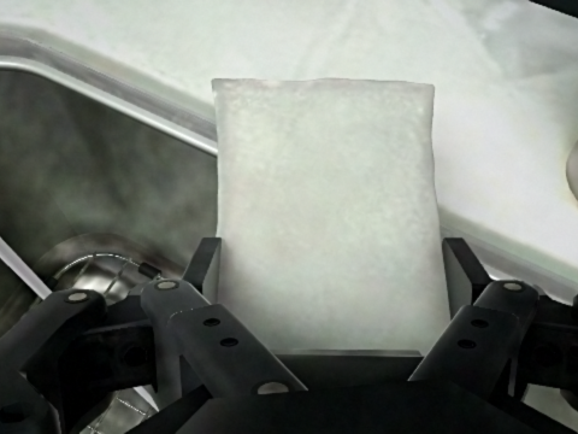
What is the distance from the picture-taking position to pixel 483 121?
315 mm

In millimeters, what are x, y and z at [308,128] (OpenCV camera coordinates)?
(7, -29, 215)

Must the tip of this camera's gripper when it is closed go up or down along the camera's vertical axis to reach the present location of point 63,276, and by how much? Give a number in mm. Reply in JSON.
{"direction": "down", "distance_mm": 34}

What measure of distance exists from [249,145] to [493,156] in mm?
143

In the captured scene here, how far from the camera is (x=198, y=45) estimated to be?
342 millimetres

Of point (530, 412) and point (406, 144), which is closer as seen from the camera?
point (530, 412)

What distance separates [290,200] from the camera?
203 millimetres

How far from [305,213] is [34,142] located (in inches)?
11.28

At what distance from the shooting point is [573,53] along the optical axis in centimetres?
33.3

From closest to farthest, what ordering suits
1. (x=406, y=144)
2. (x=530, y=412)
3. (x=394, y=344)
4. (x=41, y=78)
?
(x=530, y=412) < (x=394, y=344) < (x=406, y=144) < (x=41, y=78)

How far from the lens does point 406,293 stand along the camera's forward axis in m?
0.188

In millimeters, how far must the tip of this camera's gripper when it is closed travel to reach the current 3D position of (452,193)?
114

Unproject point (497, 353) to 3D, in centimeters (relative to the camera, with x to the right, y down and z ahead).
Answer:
(3.7, 2.4, 11.5)

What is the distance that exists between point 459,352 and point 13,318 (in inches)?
18.50

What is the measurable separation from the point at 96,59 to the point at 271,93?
15.3 centimetres

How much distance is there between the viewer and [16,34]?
34.9cm

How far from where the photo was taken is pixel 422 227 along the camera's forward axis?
198 millimetres

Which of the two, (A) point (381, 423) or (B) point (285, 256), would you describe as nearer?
(A) point (381, 423)

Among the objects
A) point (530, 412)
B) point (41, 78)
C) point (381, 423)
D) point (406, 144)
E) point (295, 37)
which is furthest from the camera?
point (41, 78)

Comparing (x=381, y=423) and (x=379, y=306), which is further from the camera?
(x=379, y=306)

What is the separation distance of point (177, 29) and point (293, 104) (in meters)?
0.153

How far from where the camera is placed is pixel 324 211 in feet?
0.657

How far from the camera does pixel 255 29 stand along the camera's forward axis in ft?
1.134

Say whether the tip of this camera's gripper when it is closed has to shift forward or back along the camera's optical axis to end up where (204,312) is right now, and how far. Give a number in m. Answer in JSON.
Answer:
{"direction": "back", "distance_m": 0.074}

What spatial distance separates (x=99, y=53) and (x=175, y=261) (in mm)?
204

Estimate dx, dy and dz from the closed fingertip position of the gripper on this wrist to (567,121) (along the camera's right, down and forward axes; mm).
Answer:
(121, -60, 109)

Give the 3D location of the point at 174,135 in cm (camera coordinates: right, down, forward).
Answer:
(-6.0, -4.2, 34.4)
